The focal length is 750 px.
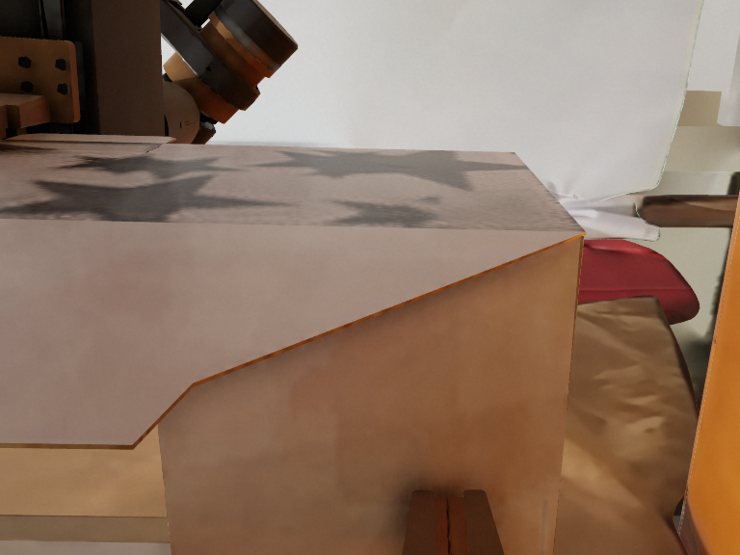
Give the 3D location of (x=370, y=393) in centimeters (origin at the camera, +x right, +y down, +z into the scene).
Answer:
(0.0, 2.1, 13.5)

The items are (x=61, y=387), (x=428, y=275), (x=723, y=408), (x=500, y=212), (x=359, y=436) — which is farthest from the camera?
(x=723, y=408)

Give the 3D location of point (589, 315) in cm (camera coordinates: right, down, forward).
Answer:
(30.0, 5.2, 100.1)

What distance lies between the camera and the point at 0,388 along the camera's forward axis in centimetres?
7.8

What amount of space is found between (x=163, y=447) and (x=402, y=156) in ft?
0.428

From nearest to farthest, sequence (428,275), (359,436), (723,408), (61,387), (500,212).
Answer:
1. (61,387)
2. (428,275)
3. (359,436)
4. (500,212)
5. (723,408)

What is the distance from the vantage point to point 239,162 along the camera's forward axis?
213mm

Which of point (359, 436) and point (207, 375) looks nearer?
point (207, 375)

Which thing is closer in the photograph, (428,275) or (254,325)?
(254,325)

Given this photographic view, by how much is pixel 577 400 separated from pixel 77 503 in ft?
1.779

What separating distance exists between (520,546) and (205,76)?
1.230 feet

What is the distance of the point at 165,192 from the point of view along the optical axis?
6.80 inches

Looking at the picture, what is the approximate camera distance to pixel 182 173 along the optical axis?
19.5cm

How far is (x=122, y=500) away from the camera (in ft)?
2.395

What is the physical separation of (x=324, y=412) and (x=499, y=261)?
1.62 inches

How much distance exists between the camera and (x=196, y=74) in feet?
1.522

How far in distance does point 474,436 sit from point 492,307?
0.089 ft

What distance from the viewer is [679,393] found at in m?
0.899

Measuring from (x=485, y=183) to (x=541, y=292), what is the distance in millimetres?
53

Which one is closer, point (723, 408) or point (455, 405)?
point (455, 405)

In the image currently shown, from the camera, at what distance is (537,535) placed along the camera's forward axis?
0.161m

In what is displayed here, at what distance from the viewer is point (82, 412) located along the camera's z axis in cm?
7.3

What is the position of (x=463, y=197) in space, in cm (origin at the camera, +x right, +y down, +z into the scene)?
(2.2, -1.9, 17.2)
